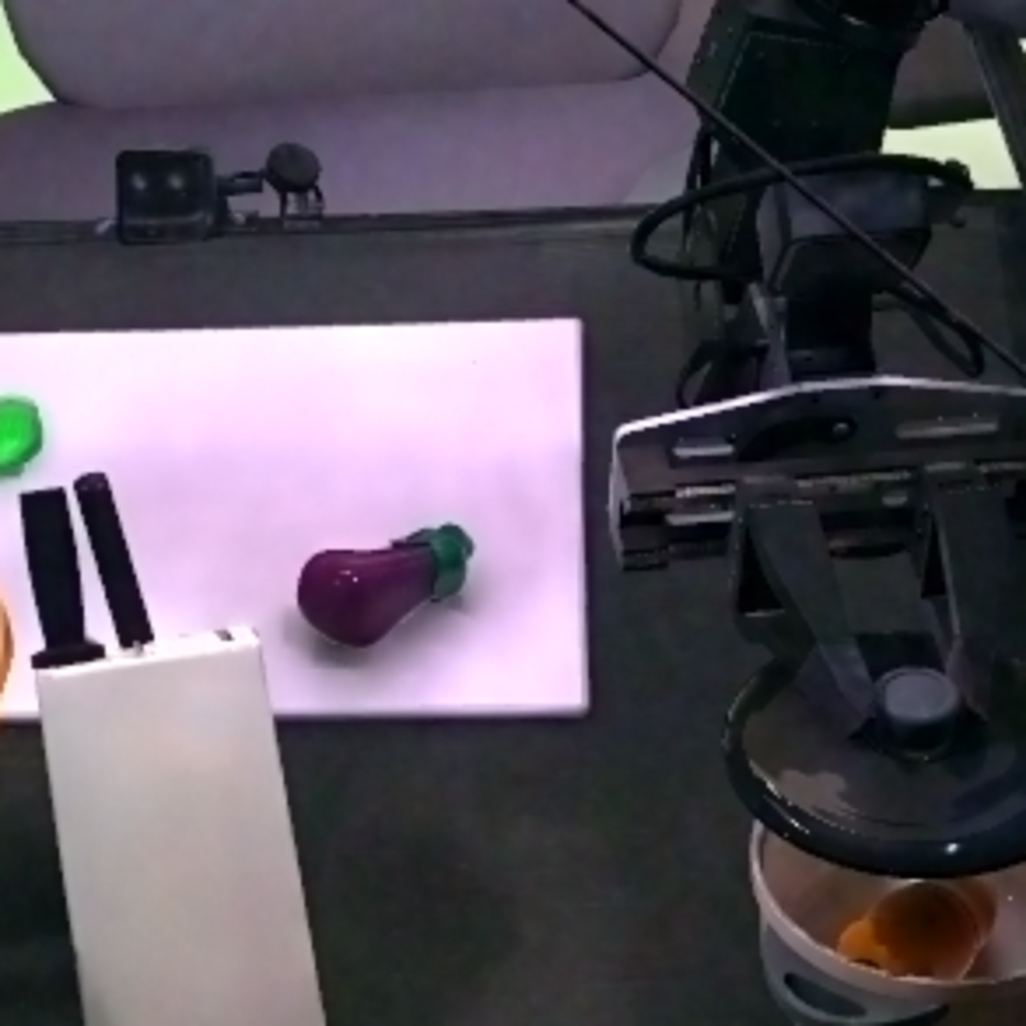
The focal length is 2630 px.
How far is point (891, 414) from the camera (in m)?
0.858
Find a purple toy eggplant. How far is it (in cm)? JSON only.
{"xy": [355, 611], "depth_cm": 100.7}
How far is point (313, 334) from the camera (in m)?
1.207
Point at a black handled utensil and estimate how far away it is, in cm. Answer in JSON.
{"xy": [47, 562], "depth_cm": 81.7}
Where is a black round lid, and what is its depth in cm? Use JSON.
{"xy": [894, 800], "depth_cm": 78.6}
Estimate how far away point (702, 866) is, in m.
0.928
